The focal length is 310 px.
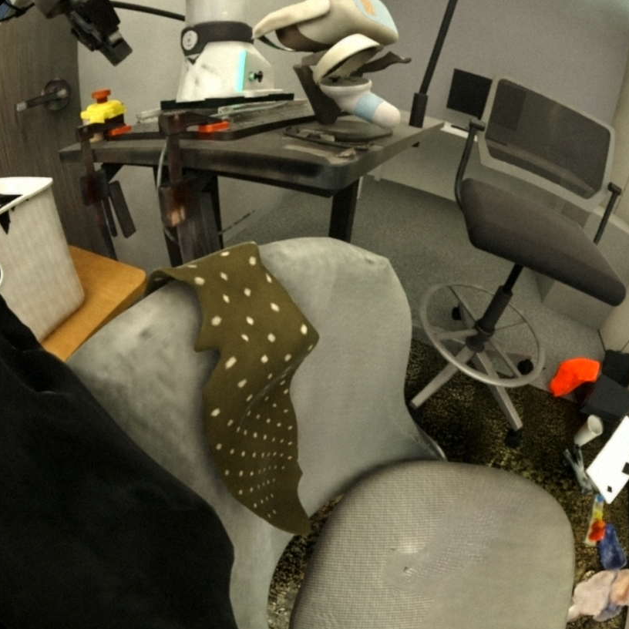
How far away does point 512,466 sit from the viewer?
0.835m

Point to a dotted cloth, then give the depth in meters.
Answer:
(264, 478), 0.201 meters

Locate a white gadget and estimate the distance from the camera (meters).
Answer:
[299, 24], 0.264 meters

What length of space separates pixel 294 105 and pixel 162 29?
0.812 meters

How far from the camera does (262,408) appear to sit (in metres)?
0.178

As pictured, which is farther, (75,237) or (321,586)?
(75,237)

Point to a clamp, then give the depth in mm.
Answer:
(173, 210), 326 mm

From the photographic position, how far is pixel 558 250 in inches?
20.82

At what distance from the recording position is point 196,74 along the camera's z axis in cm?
36.9

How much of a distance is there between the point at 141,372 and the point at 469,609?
1.504 ft

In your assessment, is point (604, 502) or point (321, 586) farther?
point (604, 502)

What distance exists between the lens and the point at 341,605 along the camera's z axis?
0.840 feet

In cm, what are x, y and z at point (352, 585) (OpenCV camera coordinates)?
(4.3, 33.5, 27.6)

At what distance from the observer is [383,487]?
38.2 centimetres

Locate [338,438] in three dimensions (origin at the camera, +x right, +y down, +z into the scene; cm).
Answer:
(2.5, 13.9, 32.4)

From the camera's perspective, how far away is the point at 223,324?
0.414ft

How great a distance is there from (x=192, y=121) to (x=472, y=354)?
3.517 ft

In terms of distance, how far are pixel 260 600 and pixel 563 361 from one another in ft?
5.408

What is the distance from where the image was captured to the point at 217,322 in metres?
0.125

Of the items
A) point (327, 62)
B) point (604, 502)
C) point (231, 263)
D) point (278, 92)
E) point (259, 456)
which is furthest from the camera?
point (604, 502)

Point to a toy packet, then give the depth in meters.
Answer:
(590, 536), 0.562 meters

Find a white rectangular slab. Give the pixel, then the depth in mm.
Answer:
[610, 474], 652 mm
